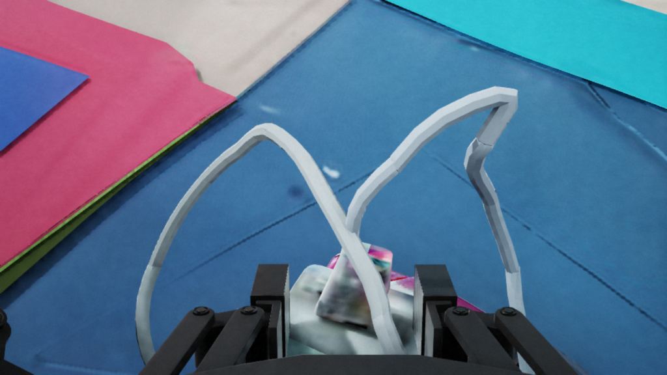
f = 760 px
distance camera the white cord at pixel (506, 98)
A rough figure will do.
~6 inches
Identify the one closer to the camera: the lime paper sheet at pixel (49, 233) or the surface at (137, 19).
The lime paper sheet at pixel (49, 233)
Along the camera's optical axis, how much farther is the surface at (301, 28) than the surface at (488, 188)? A rough figure will do.
~10 inches
What is the distance between the surface at (488, 188) and the lime paper sheet at pixel (49, 233), measured point to point? A rough figure will do.
~9 inches
The surface at (284, 346) and the surface at (641, 43): which is further from the camera?
The surface at (641, 43)
Is the surface at (115, 18) nearer to the camera than the surface at (320, 180), or the other way round?
The surface at (320, 180)
Please determine how far apart the surface at (137, 19) and the white cord at pixel (506, 98) are. A rough figure will do.
~14 inches
